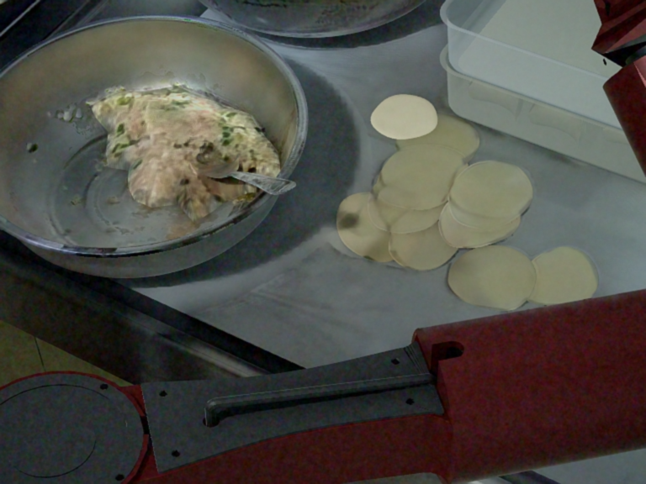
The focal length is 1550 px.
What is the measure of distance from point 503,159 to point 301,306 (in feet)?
0.717

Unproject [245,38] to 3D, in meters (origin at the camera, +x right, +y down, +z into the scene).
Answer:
(-0.062, -0.163, 1.240)

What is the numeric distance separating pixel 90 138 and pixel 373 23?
255 millimetres

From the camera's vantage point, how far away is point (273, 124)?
123.8 cm

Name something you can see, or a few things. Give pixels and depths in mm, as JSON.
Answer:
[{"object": "steel filling bowl", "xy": [86, 234], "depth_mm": 1209}, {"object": "pale yellow disc", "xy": [510, 276], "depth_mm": 1155}, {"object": "dough wrapper sheet", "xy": [416, 222], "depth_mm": 1196}]

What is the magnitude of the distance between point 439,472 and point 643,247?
513 mm

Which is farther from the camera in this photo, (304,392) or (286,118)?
(286,118)

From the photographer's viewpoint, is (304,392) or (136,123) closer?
(304,392)

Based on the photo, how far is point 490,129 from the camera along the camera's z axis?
126.9cm

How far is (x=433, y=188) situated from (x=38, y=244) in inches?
12.44

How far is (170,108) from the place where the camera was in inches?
49.44

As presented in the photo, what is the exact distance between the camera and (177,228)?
3.965 ft

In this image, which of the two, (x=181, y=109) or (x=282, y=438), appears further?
(x=181, y=109)

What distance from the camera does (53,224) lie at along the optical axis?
1.210 metres

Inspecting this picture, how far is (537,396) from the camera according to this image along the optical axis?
0.681 meters

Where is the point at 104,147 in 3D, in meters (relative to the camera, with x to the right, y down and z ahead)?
(-0.179, -0.078, 1.273)

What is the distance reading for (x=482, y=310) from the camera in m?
1.137

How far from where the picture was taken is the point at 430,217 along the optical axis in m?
1.201
